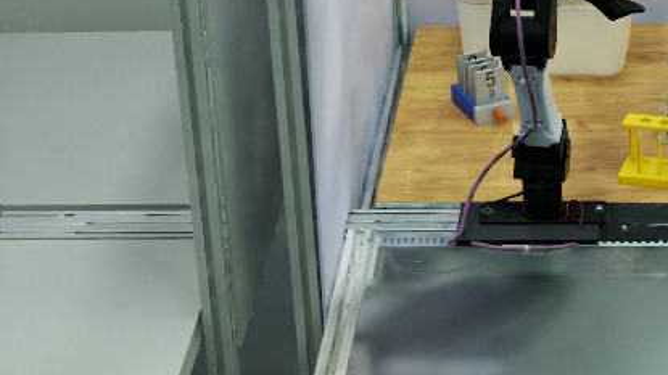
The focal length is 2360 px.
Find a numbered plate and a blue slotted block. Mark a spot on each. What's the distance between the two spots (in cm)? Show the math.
Numbered plate: at (493, 78), depth ≈ 405.8 cm
Blue slotted block: at (464, 105), depth ≈ 410.4 cm
Gap across the image ≈ 6.8 cm
Depth gap = 410.4 - 405.8 = 4.6 cm
Total distance = √(gap across the image² + depth gap²) = √(6.8² + 4.6²) = 8.2 cm
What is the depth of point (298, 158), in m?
3.44
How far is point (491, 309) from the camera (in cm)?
350.6
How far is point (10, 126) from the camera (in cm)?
416.9
